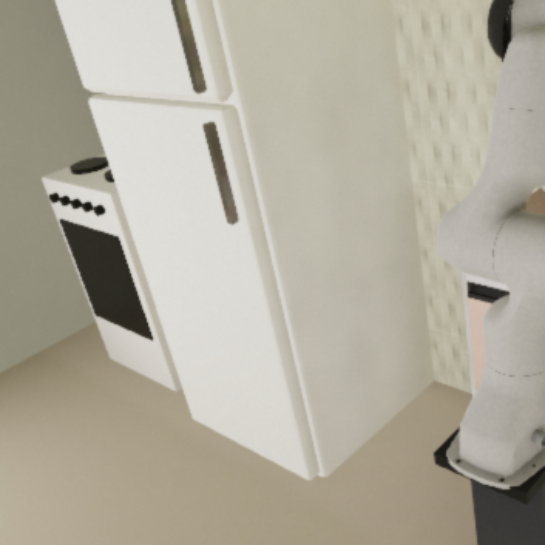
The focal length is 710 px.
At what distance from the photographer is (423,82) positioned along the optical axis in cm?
210.2

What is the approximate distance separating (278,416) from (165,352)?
2.759ft

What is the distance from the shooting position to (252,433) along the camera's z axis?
2334 mm

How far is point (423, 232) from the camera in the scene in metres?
2.359

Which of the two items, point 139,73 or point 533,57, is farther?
point 139,73

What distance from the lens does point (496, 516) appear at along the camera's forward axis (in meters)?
1.198

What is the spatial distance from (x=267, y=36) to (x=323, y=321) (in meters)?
0.805

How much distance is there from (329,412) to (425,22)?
119.1 centimetres

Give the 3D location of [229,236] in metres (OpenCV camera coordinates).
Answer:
(-0.108, -0.092, 1.915)

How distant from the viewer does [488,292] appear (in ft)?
5.405

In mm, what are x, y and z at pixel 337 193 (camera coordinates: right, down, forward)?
(188, -222, 2022)

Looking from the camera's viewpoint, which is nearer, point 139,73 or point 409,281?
point 139,73

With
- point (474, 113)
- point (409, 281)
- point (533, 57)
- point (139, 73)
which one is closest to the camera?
point (533, 57)

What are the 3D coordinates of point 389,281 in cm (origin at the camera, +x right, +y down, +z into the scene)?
(38.2, 3.1, 227.1)

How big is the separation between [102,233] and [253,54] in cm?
122.8

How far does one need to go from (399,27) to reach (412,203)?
53.4 centimetres

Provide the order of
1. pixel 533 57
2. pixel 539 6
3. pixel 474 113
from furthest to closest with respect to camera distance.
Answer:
pixel 474 113 > pixel 539 6 > pixel 533 57

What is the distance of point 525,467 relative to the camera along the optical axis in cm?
104.8

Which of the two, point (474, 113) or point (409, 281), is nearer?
point (474, 113)

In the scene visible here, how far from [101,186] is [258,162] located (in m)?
1.042

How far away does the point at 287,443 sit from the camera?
2191 mm

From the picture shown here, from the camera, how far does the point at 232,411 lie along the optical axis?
7.772ft

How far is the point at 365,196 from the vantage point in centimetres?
210.6
